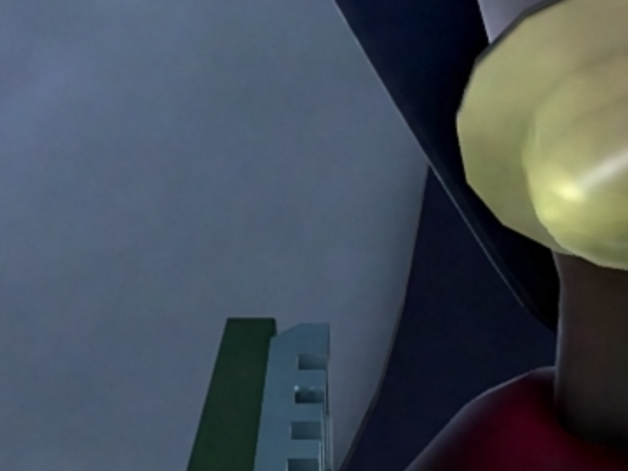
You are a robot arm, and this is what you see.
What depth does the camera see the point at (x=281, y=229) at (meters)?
0.231 meters.
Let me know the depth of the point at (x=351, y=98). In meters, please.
0.214 meters.
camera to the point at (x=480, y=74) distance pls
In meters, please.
0.083 meters.
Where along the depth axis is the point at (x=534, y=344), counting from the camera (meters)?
0.240 meters.
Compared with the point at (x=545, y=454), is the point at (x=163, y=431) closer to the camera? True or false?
False.
